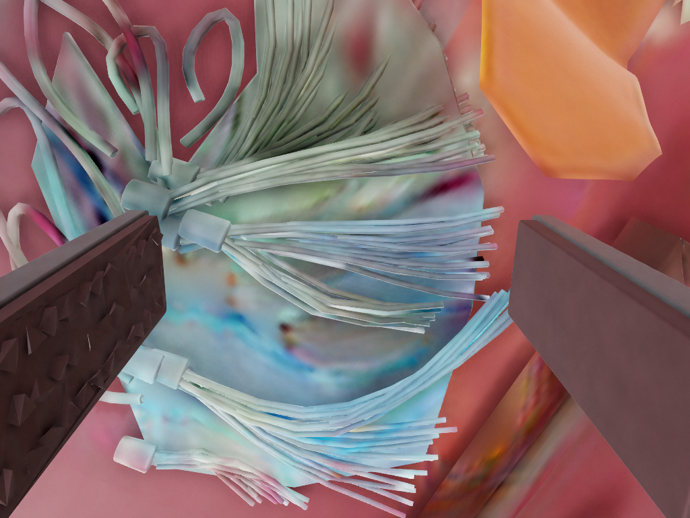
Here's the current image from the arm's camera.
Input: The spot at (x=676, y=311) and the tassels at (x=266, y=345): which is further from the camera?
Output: the tassels at (x=266, y=345)
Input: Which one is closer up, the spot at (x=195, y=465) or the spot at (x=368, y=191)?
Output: the spot at (x=368, y=191)
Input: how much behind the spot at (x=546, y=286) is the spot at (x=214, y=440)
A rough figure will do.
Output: roughly 6 cm
